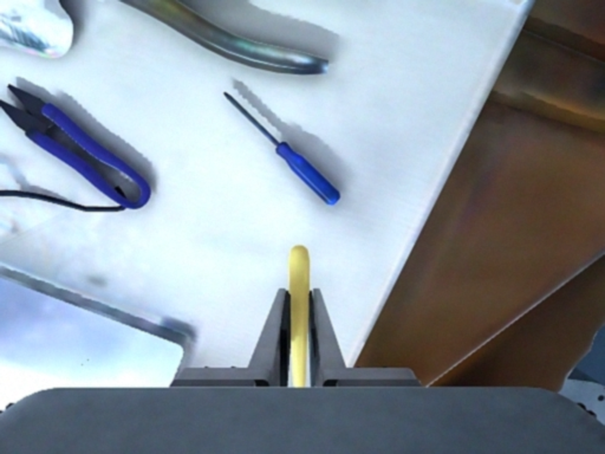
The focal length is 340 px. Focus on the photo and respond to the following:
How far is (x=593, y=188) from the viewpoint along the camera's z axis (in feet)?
0.954

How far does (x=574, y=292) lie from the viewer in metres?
0.325

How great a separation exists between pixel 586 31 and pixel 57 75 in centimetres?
43.7

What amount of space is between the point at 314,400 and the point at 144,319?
0.188m

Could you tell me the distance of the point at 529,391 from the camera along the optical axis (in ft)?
0.273

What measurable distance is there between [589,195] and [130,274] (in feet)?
1.225

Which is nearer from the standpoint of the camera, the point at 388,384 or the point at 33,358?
the point at 388,384

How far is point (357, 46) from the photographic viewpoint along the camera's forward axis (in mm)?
208

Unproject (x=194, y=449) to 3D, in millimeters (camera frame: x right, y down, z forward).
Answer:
(-21, 43, 65)

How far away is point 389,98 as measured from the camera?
21.2 centimetres

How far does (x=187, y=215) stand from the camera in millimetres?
221

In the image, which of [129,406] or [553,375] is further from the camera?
[553,375]

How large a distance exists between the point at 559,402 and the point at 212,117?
20.9 cm

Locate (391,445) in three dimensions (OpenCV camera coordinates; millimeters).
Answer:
(17, 43, 66)

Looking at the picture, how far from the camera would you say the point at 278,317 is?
0.148m

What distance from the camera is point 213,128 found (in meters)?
0.214

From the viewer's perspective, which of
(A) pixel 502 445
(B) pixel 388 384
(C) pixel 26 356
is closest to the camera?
(A) pixel 502 445
